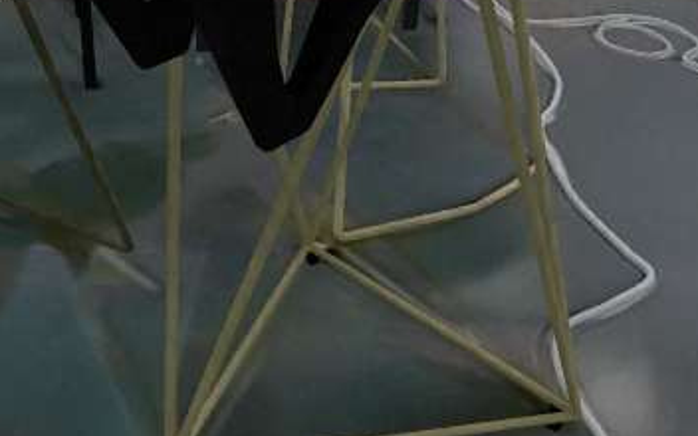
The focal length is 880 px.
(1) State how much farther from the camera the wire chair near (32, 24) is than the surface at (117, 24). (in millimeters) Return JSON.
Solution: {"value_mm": 756}
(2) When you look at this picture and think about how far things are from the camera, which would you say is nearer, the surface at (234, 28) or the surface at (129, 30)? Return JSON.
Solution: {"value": "surface at (234, 28)"}
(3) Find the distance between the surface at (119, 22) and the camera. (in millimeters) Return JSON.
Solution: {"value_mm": 210}
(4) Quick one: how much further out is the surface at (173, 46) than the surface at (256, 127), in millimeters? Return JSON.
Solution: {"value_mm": 32}
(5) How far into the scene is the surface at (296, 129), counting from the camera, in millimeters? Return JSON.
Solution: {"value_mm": 206}
